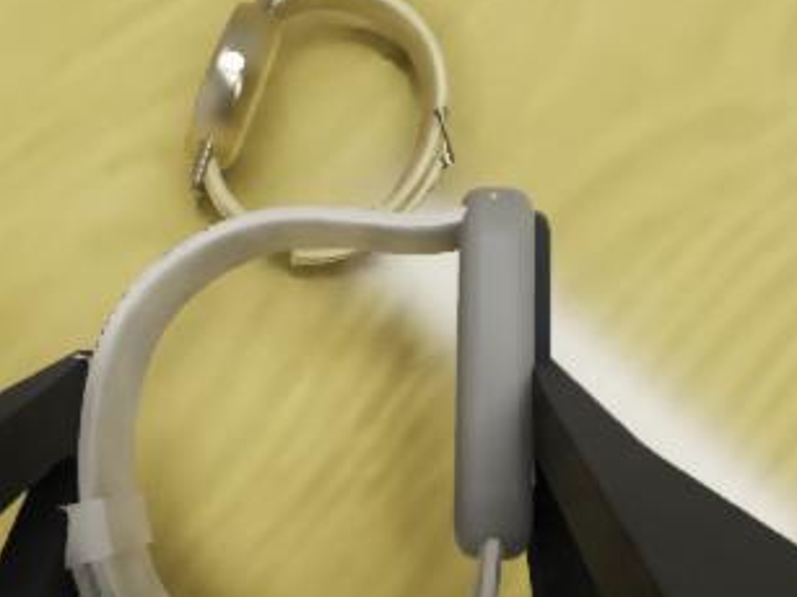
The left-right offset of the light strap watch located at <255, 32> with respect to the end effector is 14 millimetres to the left.
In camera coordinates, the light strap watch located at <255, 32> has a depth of 148 millimetres.
